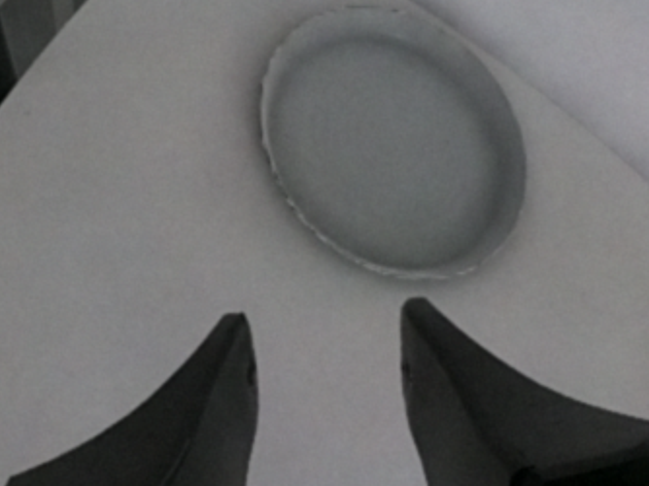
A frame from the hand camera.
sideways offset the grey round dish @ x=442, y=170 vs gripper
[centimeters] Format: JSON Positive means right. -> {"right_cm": 8.5}
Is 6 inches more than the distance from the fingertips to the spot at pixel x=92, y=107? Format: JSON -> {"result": false}
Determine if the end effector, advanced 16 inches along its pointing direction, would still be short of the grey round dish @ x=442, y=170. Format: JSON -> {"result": false}
